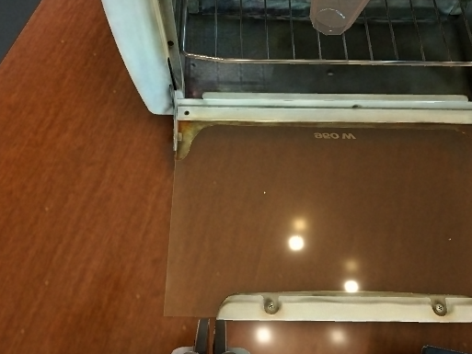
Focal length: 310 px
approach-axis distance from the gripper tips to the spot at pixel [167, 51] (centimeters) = 5.3
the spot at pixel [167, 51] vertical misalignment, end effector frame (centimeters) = up: 18.6
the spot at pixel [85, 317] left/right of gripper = left
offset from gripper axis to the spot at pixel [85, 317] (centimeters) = left: 10.5, down: 1.7
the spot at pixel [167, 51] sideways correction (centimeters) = left: 3.3
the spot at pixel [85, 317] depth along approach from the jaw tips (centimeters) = 5.3
